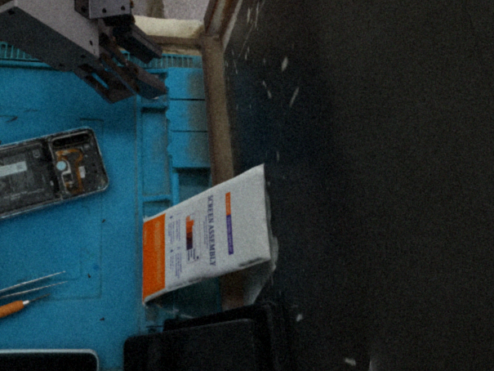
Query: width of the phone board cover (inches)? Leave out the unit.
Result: 1.9
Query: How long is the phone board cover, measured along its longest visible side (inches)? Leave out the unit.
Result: 2.7
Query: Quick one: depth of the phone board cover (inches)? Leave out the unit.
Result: 22.1
